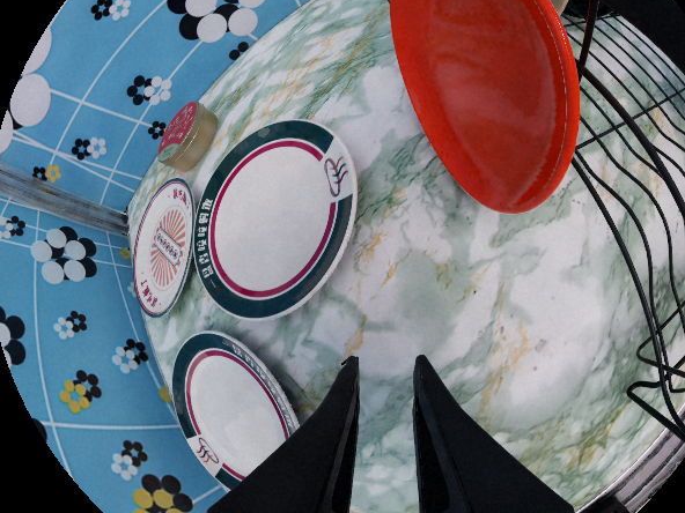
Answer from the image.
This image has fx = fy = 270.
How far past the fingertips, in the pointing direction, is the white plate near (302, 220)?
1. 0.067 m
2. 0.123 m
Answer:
2.
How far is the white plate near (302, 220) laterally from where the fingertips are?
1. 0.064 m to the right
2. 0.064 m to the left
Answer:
2.
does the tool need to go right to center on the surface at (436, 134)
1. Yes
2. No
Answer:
1.
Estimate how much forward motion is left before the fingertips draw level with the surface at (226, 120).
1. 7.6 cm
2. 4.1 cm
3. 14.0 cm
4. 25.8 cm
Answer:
4.
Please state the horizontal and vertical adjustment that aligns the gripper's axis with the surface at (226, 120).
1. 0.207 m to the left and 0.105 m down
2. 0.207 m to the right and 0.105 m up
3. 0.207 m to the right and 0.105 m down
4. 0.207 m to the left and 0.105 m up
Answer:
4.
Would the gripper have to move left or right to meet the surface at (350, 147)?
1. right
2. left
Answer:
2.
